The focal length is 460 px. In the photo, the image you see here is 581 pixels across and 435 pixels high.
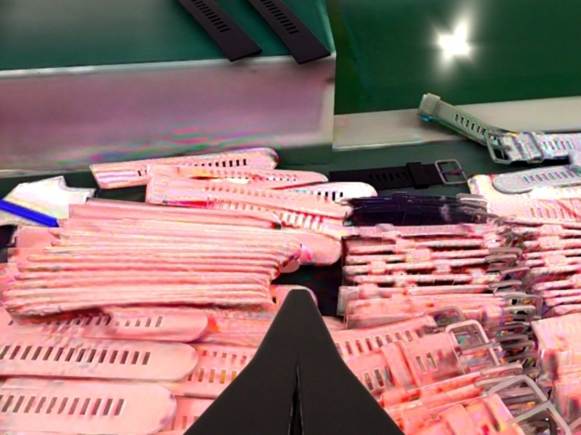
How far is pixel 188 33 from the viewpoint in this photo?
29.8cm

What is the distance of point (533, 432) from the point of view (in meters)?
0.18

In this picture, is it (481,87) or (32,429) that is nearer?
(32,429)

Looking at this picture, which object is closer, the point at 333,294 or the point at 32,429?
the point at 32,429

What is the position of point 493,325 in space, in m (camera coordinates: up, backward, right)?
(-0.054, -0.230, 0.102)

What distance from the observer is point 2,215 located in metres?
0.30

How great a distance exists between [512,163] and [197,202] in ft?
0.75

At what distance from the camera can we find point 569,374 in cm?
20.2

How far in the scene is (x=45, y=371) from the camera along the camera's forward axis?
19.5cm

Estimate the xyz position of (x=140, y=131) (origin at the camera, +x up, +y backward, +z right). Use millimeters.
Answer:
(58, -305, -100)

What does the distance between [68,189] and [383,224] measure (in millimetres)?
215

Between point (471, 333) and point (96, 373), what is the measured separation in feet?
0.55

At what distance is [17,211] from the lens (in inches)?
11.71

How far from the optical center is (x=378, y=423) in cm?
6.0

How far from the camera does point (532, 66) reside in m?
0.43

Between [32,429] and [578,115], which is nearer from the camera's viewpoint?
[32,429]

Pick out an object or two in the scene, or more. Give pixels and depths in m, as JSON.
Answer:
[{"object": "long black strap", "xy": [285, 20], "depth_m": 0.299}, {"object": "long pink strap", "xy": [175, 195], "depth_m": 0.292}, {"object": "short black buckle strap", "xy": [426, 172], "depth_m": 0.327}]

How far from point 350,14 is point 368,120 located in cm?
19.5
